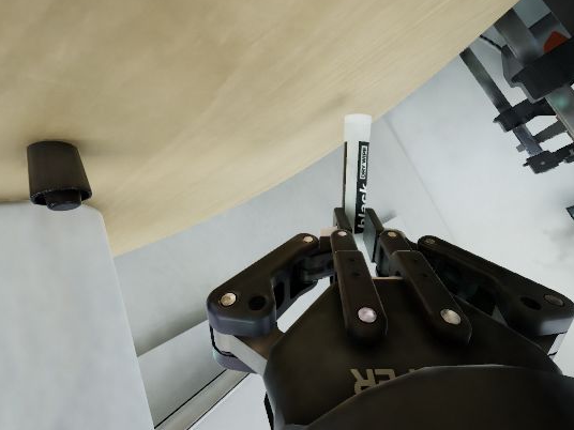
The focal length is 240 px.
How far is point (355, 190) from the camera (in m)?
0.160
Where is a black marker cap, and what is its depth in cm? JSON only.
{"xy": [54, 185], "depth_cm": 9.3}
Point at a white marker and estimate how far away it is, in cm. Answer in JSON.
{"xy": [351, 190], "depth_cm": 16.1}
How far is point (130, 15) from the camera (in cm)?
7.1
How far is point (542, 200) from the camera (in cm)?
123.2
